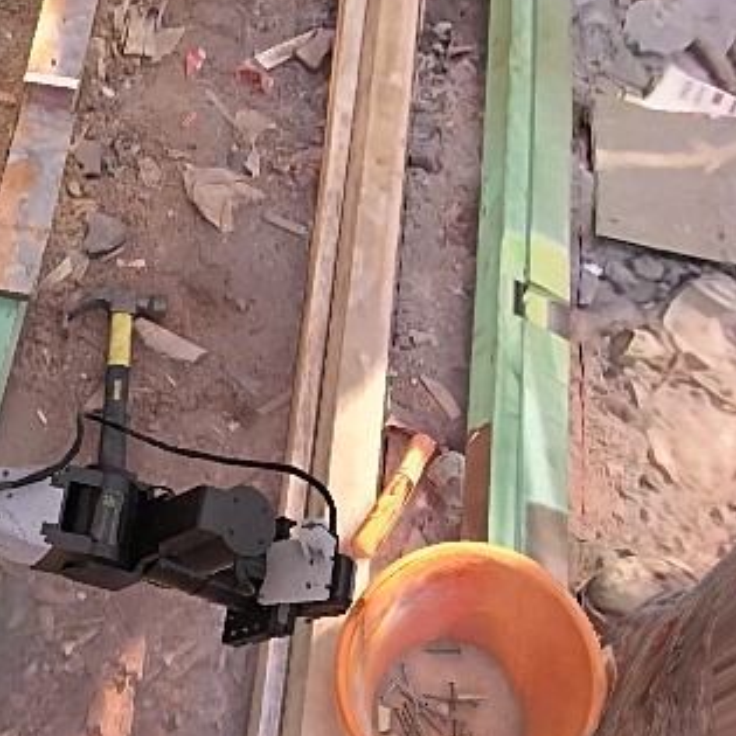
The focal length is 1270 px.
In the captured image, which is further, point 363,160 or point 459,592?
point 363,160

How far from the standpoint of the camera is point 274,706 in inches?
50.57

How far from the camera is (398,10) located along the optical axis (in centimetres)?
171.4

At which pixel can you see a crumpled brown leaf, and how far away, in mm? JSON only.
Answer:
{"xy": [211, 202], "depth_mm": 1606}

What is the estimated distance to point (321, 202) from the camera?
1588 millimetres

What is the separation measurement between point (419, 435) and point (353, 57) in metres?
0.543

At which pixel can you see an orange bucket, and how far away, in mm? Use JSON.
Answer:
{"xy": [498, 594], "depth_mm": 1322}

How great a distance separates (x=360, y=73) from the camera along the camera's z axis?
1672 mm

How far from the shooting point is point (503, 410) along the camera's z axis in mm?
1445

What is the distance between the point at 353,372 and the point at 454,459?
15.6 cm

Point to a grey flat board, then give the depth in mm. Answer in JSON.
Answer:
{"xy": [655, 150], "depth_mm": 1805}

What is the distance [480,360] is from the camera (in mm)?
1499

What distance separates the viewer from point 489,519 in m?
1.372

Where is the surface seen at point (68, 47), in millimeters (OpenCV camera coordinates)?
(-361, -389, 1563)

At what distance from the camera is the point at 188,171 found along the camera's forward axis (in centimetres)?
163.4

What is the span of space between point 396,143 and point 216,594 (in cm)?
72.6

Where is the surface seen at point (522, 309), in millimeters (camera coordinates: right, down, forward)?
(186, -70, 1526)

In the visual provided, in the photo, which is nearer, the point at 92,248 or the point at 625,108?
the point at 92,248

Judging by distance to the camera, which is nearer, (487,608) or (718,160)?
(487,608)

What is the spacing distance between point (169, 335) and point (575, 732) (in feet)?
2.157
